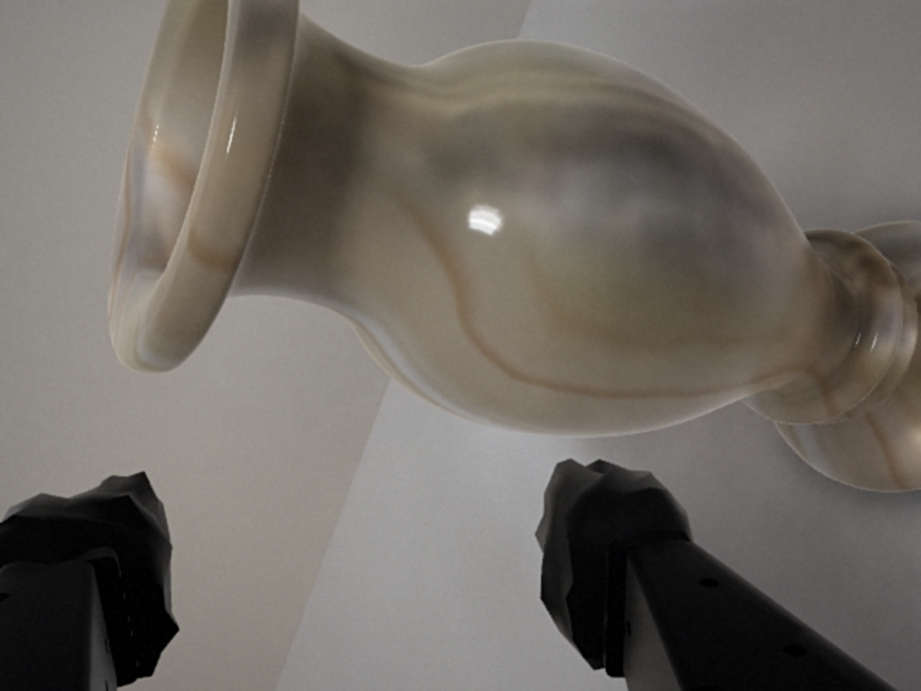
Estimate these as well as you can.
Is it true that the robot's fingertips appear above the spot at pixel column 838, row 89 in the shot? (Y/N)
N
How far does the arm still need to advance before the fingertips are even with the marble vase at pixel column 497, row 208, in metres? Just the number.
0.037
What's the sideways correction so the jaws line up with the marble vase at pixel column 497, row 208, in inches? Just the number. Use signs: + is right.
0.5
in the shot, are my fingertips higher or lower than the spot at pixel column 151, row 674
higher
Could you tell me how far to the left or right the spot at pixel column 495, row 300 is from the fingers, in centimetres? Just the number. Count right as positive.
1.3
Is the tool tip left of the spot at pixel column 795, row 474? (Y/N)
Y
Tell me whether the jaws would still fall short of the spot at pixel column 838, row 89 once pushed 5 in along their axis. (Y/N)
Y
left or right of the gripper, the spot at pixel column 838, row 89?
right
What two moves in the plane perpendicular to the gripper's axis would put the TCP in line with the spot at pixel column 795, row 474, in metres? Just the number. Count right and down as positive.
[0.109, 0.066]
